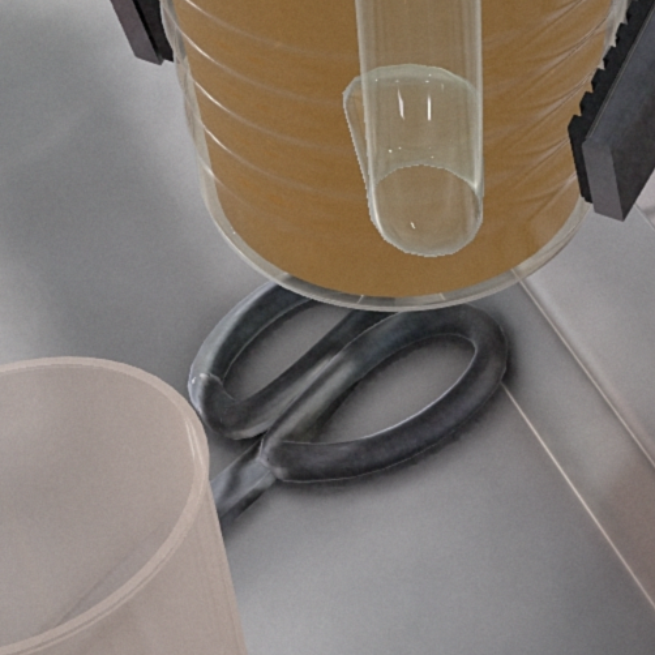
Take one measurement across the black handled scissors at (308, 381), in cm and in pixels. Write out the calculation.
Real size: about 8.2 cm
Opposite edges: (203, 422), (487, 313)
Size in pixels = sqrt((487 - 203)^2 + (422 - 313)^2) = 304 px
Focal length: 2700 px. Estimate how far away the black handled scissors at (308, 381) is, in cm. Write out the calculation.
Distance = focal length * real size / size in pixels = 2700 * 8.2 / 304 = 72.8 cm
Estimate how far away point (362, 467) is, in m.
0.698
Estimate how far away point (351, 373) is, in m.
0.724
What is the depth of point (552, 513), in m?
0.680
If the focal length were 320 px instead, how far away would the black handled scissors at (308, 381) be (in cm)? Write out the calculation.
Distance = focal length * real size / size in pixels = 320 * 8.2 / 304 = 8.6 cm
